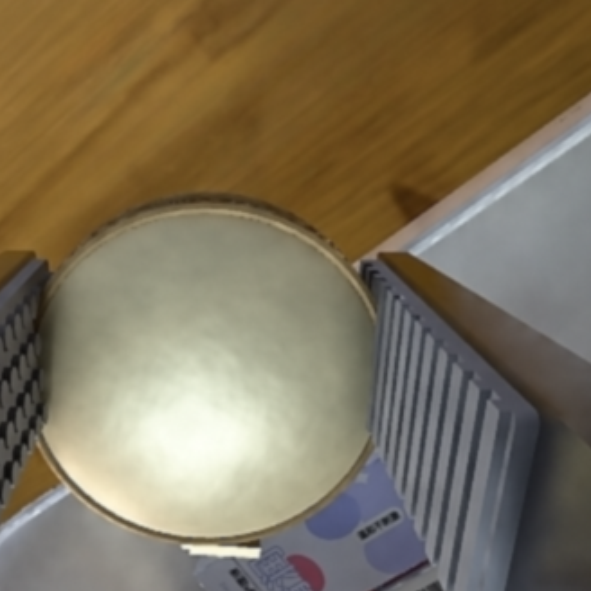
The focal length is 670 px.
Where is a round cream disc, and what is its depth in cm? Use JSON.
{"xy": [193, 300], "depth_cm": 8.7}
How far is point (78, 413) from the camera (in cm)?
9.3
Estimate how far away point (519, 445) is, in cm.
5.3
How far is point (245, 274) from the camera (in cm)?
8.6
